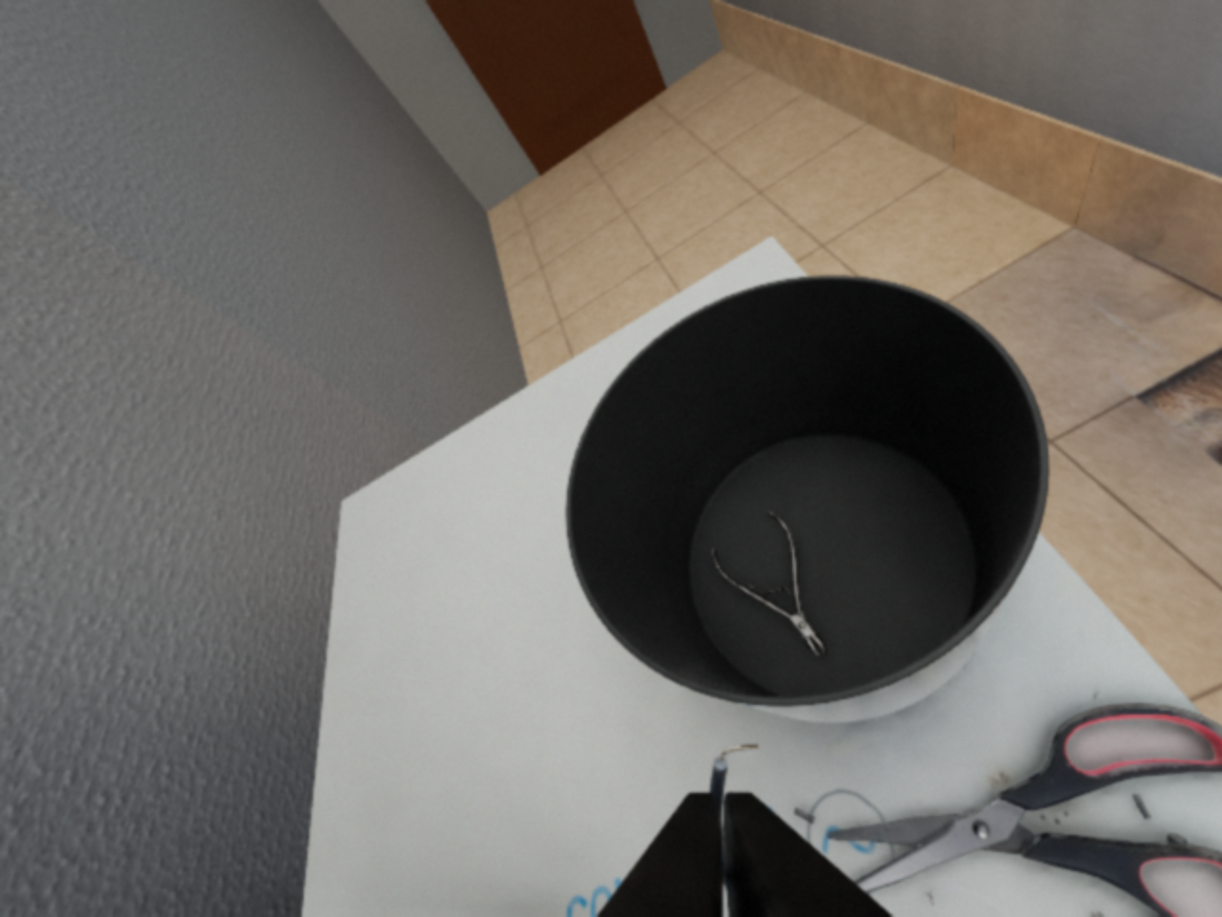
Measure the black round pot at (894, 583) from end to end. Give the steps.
Physical size ≈ 21.4 cm
Edge pixels: (705, 695), (909, 286)
Apparent size = sqrt((909 - 705)^2 + (695 - 286)^2) = 457 px
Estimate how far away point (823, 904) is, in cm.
4.5
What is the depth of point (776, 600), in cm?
32.8
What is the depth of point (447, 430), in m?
1.085
